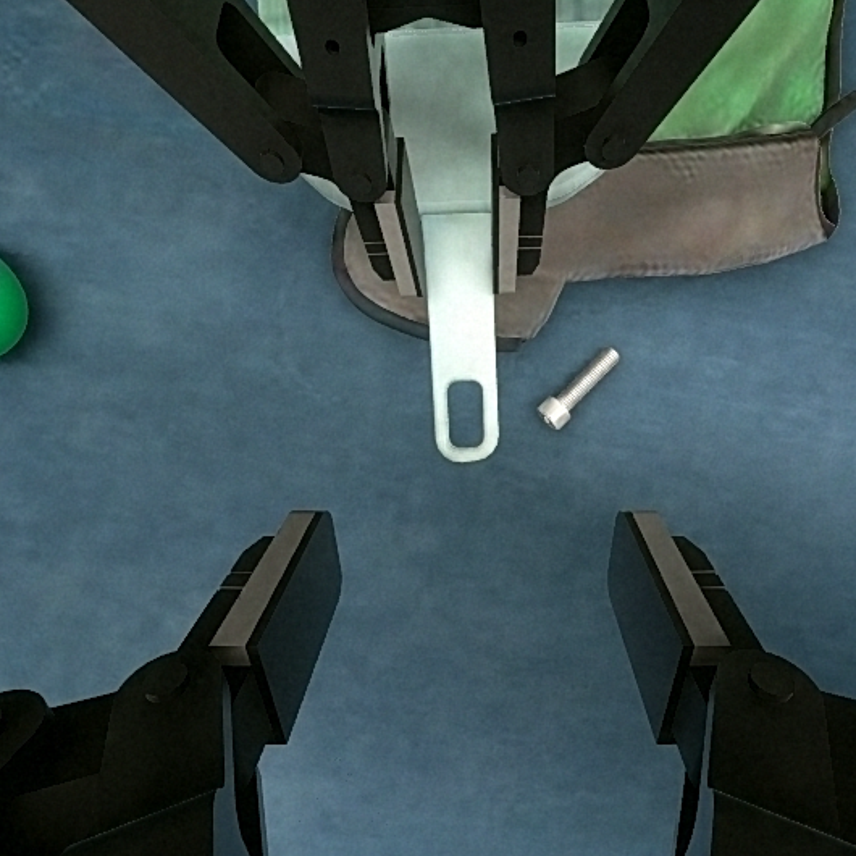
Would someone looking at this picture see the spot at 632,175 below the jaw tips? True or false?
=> False.
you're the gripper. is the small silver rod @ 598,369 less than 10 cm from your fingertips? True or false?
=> False.
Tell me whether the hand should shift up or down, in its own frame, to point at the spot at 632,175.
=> Up.
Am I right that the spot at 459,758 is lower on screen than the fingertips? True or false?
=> True.
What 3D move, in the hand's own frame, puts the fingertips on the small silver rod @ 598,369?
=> Right by 6.1 cm, down by 1.6 cm and forward by 17.3 cm.
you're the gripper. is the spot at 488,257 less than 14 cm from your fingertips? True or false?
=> True.
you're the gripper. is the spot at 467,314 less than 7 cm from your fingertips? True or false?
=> False.
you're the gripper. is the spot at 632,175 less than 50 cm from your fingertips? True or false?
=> True.
